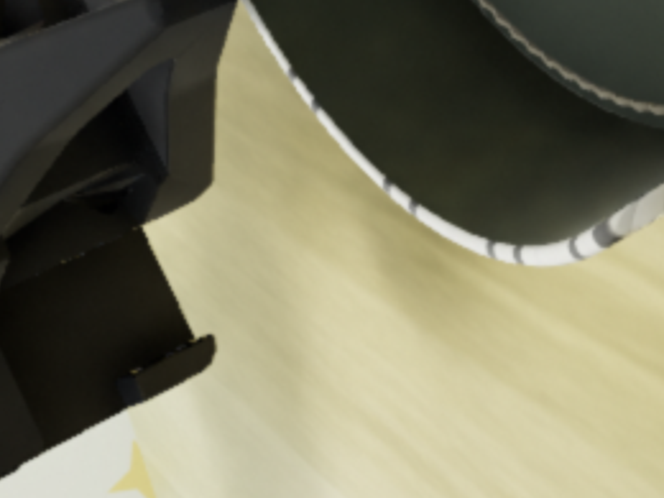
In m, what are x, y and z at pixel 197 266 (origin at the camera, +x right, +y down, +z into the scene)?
(-0.035, 0.005, 0.455)

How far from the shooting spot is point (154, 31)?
22.5cm

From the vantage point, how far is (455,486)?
13.92 inches

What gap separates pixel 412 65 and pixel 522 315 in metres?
0.071

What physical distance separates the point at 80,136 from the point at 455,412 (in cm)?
9.8

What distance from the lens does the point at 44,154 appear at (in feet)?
0.807

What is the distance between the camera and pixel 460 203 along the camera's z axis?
211 millimetres

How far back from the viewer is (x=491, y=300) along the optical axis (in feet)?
0.984

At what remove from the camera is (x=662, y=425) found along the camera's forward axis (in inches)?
10.43

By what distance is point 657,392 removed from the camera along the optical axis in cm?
26.2

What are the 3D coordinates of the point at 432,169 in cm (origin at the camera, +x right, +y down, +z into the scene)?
(1.3, -1.0, 21.8)

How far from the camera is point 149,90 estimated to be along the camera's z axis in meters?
0.267

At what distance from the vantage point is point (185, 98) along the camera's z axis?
0.262m

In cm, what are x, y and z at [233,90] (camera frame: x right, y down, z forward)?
(-2.1, -3.4, 37.2)

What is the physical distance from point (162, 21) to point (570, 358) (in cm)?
9.6
